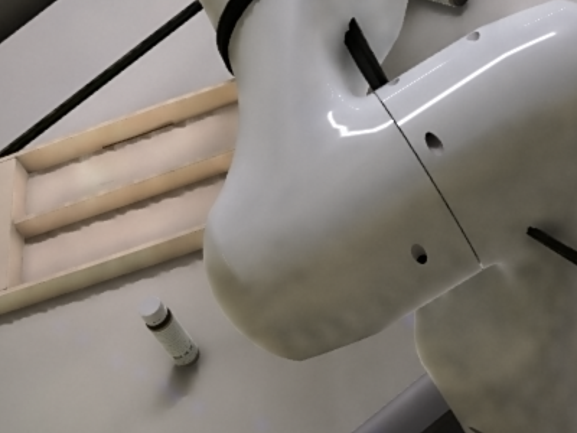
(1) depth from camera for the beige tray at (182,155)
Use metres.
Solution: Depth: 1.708 m.
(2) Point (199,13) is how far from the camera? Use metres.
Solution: Close to 1.838 m.
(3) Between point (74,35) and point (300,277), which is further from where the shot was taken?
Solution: That's point (74,35).
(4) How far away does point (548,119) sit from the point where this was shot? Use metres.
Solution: Its depth is about 0.887 m.
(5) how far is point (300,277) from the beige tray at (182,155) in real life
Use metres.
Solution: Best guess: 0.824 m.
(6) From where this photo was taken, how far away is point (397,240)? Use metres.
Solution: Around 0.893 m.
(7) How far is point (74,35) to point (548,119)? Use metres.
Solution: Approximately 1.085 m.
